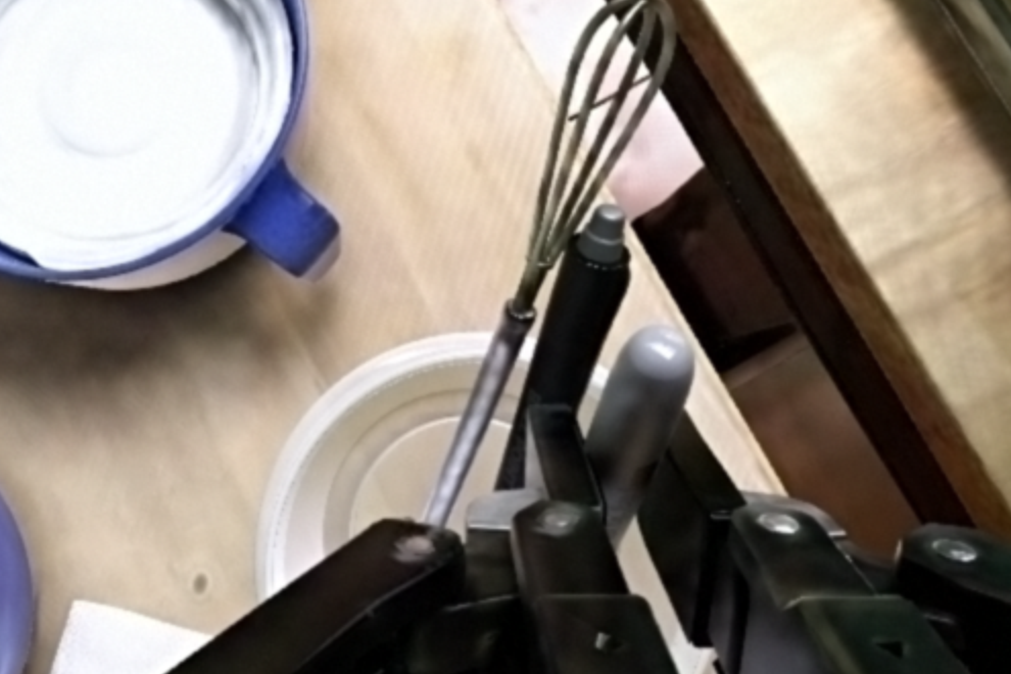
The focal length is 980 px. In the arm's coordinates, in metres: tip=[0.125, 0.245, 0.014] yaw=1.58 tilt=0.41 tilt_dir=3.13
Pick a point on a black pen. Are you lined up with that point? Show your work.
Black pen: at (579, 317)
Spot straight below the gripper: (539, 449)
Offset right in the picture: about -0.004 m
Offset up in the picture: about 0.025 m
Picture right, in the arm's axes = (cos(yaw), sin(yaw)) = (cos(1.58), sin(1.58)) = (-0.009, 1.000)
Picture up, in the arm's axes = (-sin(yaw), cos(yaw)) = (-1.000, -0.009)
Move = offset right * picture right + offset up * picture up = -0.004 * (-0.009, 1.000) + 0.025 * (-1.000, -0.009) = (-0.025, -0.004) m
New position = tip + move = (0.125, 0.245) + (-0.025, -0.004) = (0.100, 0.241) m
Length of the move = sqrt((-0.025)^2 + (-0.004)^2) = 0.025 m
Lined up (within 0.02 m)? 0.025 >= 0.02, so no
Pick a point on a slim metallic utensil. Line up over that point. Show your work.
Slim metallic utensil: at (454, 483)
Spot straight below the gripper: (539, 449)
Offset right in the picture: about -0.024 m
Offset up in the picture: about -0.006 m
Picture right, in the arm's axes = (cos(yaw), sin(yaw)) = (cos(1.58), sin(1.58)) = (-0.009, 1.000)
Picture up, in the arm's axes = (-sin(yaw), cos(yaw)) = (-1.000, -0.009)
Move = offset right * picture right + offset up * picture up = -0.024 * (-0.009, 1.000) + (-0.006) * (-1.000, -0.009) = (0.006, -0.024) m
New position = tip + move = (0.125, 0.245) + (0.006, -0.024) = (0.131, 0.221) m
Length of the move = sqrt(0.006^2 + (-0.024)^2) = 0.025 m
Lined up before moving (within 0.02 m)? 0.025 >= 0.02, so no
